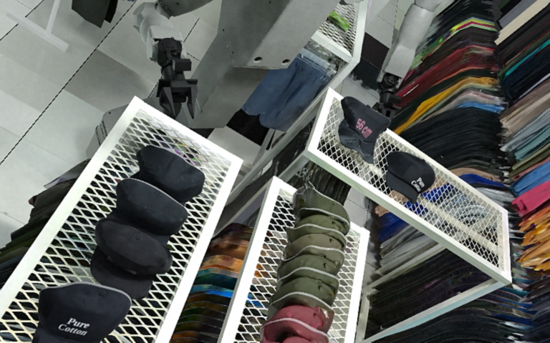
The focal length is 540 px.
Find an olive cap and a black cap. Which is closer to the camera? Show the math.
Olive cap: pixel (303, 279), depth ~ 149.7 cm
Black cap: pixel (104, 309), depth ~ 117.4 cm
Depths: 117.4 < 149.7
Answer: black cap
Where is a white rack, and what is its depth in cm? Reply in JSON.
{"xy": [324, 100], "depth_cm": 214.3}
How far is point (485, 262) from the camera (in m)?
2.121
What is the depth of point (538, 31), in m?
3.054
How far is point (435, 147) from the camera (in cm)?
314.8
